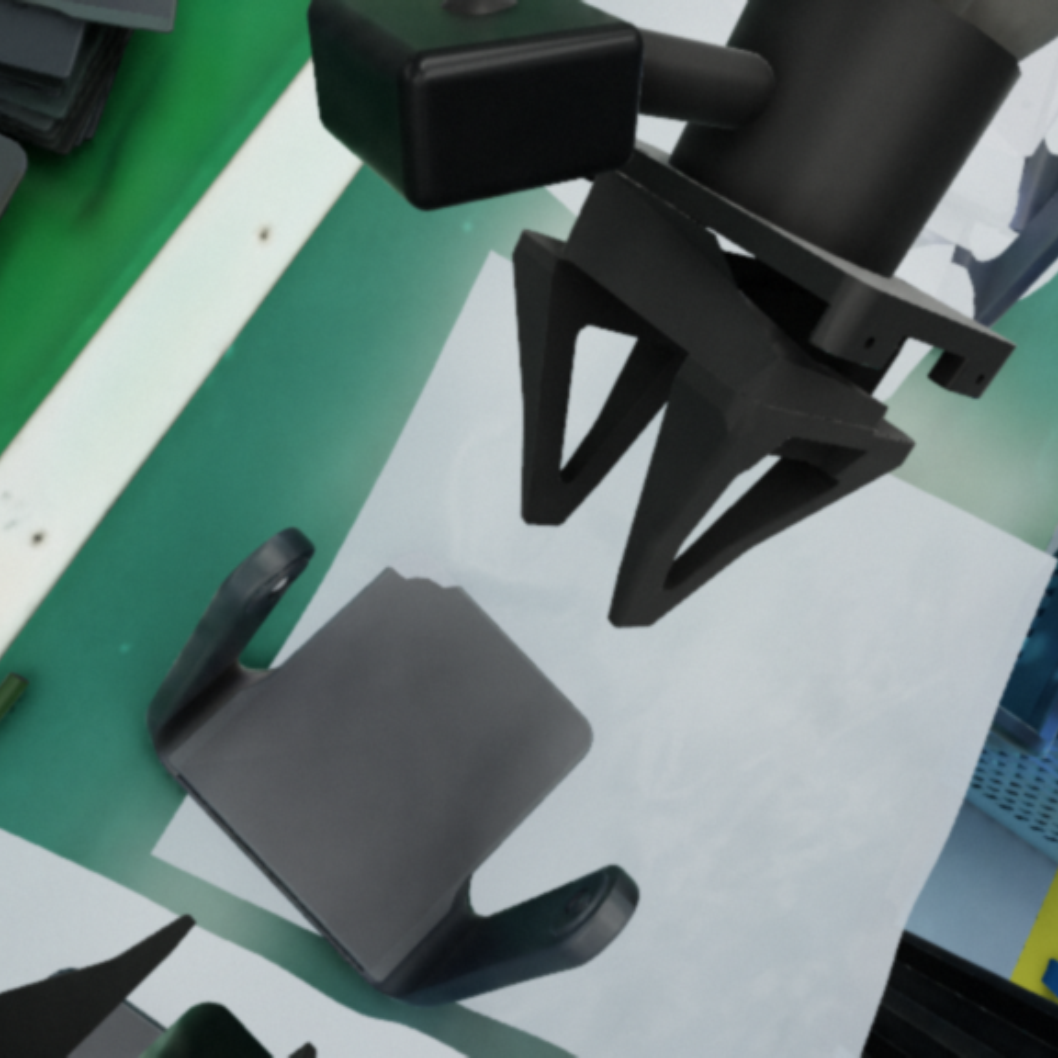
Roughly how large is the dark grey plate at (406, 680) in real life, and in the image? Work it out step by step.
Actual size ~ 14.5 cm
Edge pixels: (271, 871), (514, 641)
Size in the image = sqrt((514 - 271)**2 + (871 - 641)**2) = 335 px
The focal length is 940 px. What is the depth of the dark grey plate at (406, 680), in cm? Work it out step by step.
Distance = focal length * actual size / size in the image = 940 * 14.5 / 335 = 40.7 cm
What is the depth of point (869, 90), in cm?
17.4
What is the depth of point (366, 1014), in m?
0.412
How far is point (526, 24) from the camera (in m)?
0.140
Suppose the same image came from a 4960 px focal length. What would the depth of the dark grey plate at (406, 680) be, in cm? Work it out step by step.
Distance = focal length * actual size / size in the image = 4960 * 14.5 / 335 = 214.7 cm
